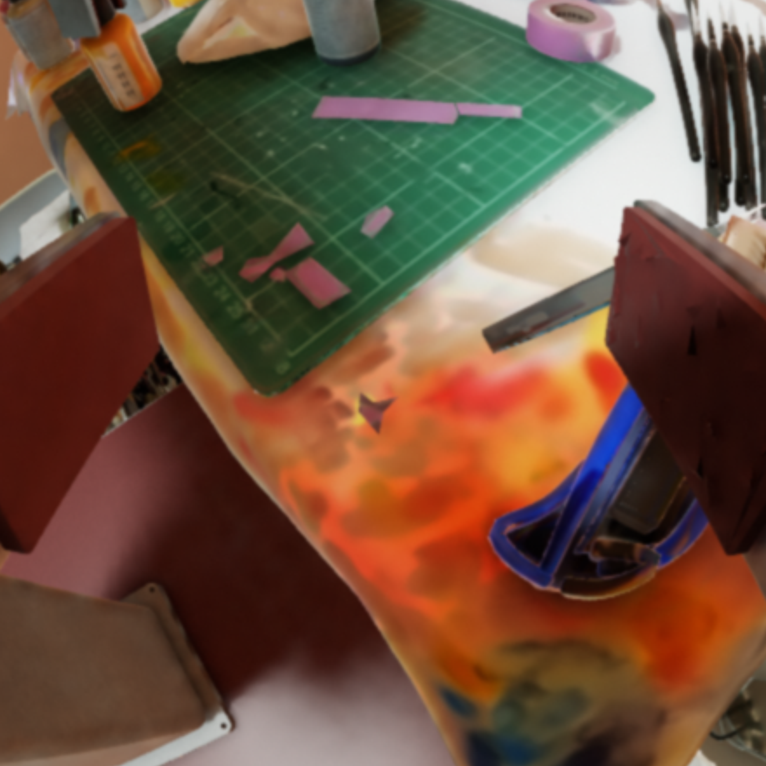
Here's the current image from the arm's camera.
(1) Which way is the green cutting mat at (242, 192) from the gripper, left or right?
Solution: Confirmed: left.
(2) fingers to the small orange paint bottle at (131, 89) how far
Solution: Distance is 25.5cm.
(3) Quick one: lateral offset from the jaws to the paintbrush at (742, 140)?
Solution: About 15.0cm to the right.
(4) Are the gripper fingertips closer than 12cm to the point at (108, 79)? Write 1 for yes and 0 for no.
Solution: 0
(5) What is the depth gap between the gripper fingertips and the green cutting mat, along the approach direction only?
Solution: 15.6cm ahead.
(6) How far forward of the tool tip is the paintbrush at (742, 140), along the tool axis?
Solution: 14.0cm in the pointing direction.
(7) How far across, left or right, is the point at (554, 176) from the jaws?
Solution: From here, 6.6cm to the right.
(8) Along the line the hand is pointing, how far ahead of the fingertips does the point at (554, 176) lie?
Solution: The point at (554, 176): 14.1cm.
